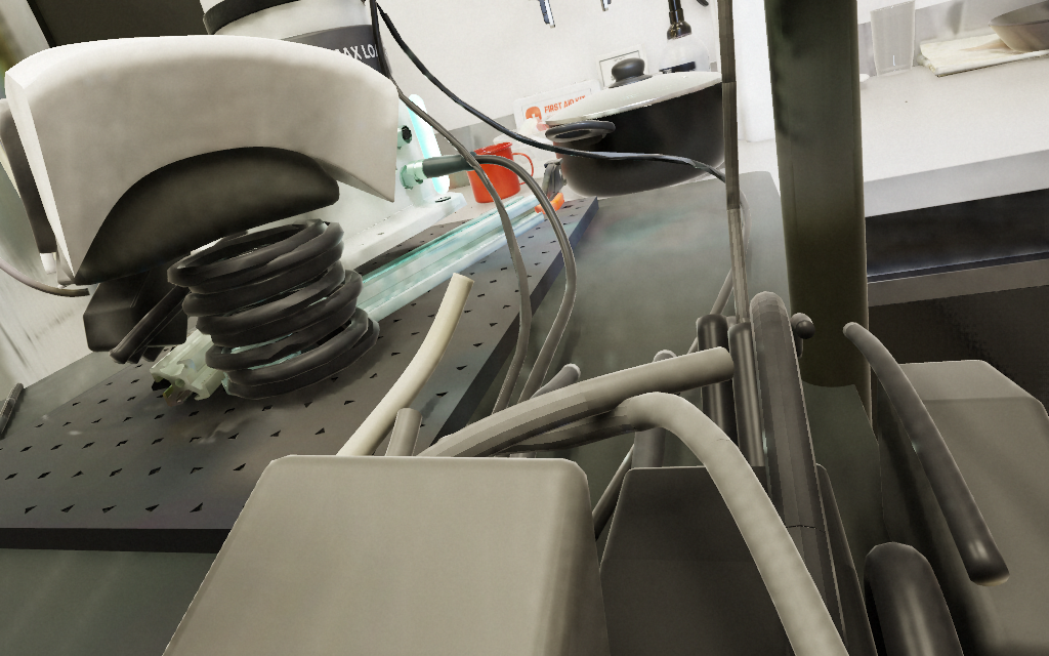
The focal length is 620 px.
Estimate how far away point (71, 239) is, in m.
0.223
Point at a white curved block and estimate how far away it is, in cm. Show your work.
Pixel: (232, 121)
Endpoints: (15, 183), (388, 78)
Size in pixels = √((388 - 15)² + (183 - 78)²) = 387 px
True size ≈ 18.0 cm
Depth = focal length · true size / size in pixels = 620 · 18.0 / 387 = 28.8 cm
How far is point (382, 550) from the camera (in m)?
0.069
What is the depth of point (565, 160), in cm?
81.9
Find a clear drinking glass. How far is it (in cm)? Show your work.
Pixel: (899, 31)
Endpoints: (892, 5), (898, 73)
Size in pixels = √((898 - 892)² + (73 - 5)²) = 68 px
True size ≈ 11.9 cm
Depth = focal length · true size / size in pixels = 620 · 11.9 / 68 = 108.5 cm
